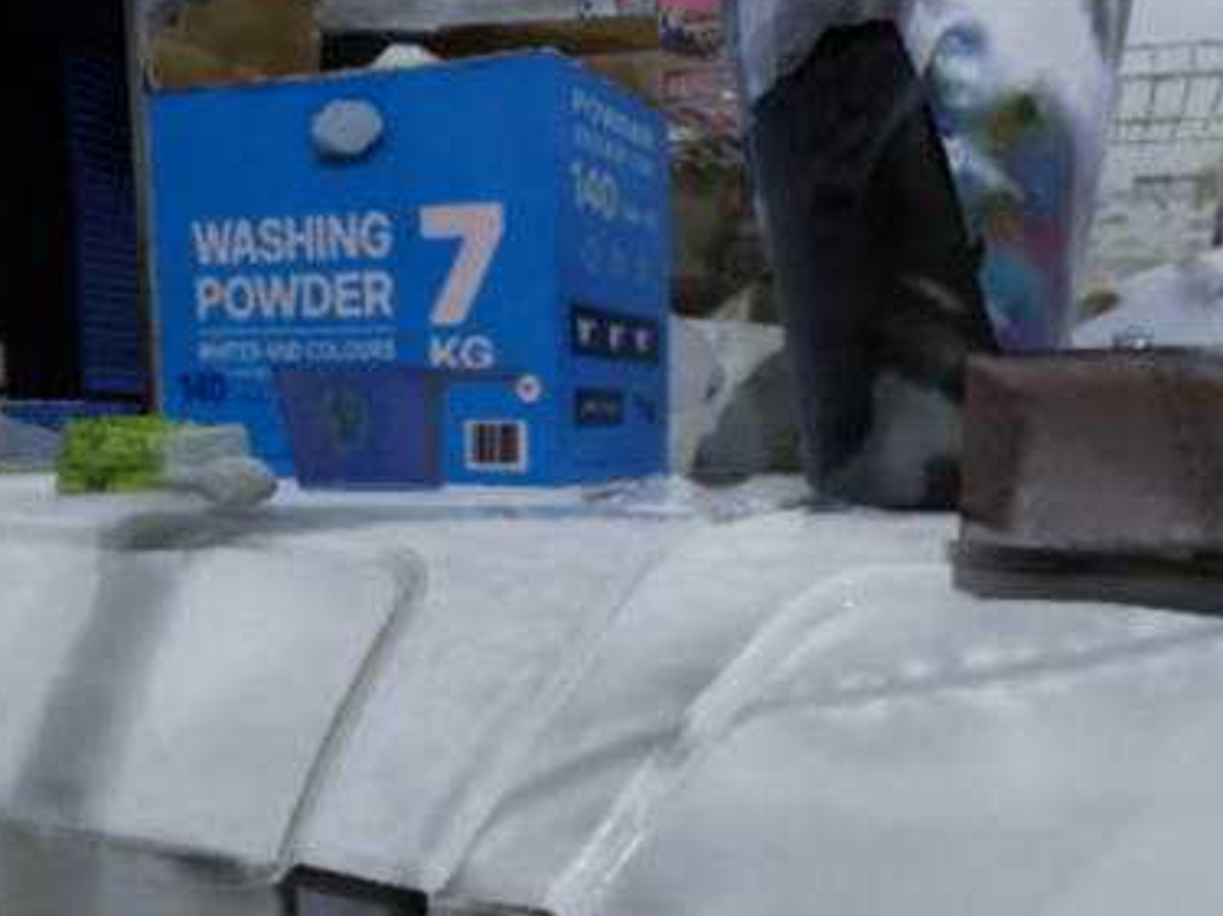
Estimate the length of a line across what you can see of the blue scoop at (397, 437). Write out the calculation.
Real span ≈ 6.5 cm
Edges: (397, 365), (397, 492)
Span in the image = 492 - 365 = 127 px
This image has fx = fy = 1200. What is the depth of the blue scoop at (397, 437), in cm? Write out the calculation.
Distance = focal length · real span / span in the image = 1200 · 6.5 / 127 = 61.4 cm
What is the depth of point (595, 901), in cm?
32.1
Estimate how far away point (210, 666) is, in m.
0.43
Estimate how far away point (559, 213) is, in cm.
67.2
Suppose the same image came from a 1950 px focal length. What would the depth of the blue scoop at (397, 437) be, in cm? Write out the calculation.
Distance = focal length · real span / span in the image = 1950 · 6.5 / 127 = 99.8 cm
